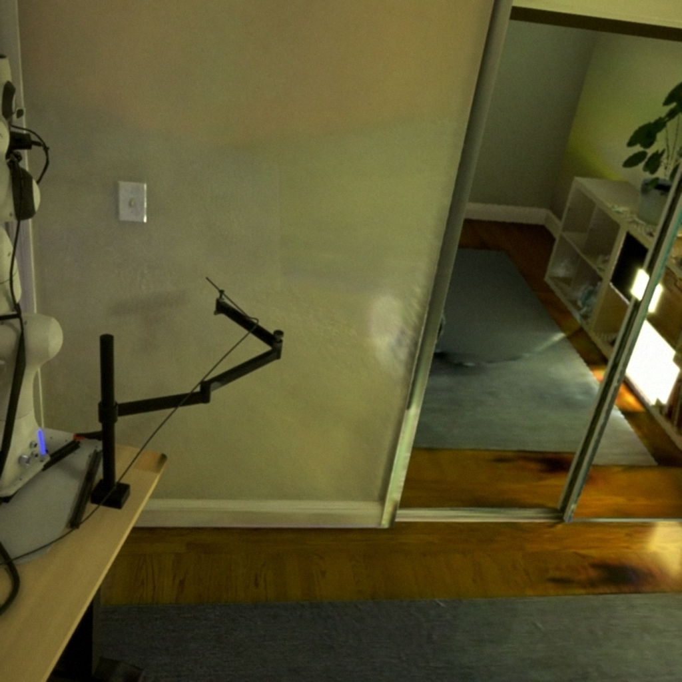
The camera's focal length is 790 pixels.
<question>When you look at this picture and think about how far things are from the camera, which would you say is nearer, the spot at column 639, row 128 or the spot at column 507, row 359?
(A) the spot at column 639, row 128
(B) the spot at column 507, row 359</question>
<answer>(A) the spot at column 639, row 128</answer>
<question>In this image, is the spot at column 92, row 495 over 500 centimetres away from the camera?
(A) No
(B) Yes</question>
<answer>(A) No</answer>
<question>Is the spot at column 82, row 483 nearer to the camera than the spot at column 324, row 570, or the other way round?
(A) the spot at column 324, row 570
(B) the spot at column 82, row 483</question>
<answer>(B) the spot at column 82, row 483</answer>
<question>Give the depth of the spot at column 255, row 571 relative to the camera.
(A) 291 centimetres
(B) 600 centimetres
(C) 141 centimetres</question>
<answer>(A) 291 centimetres</answer>
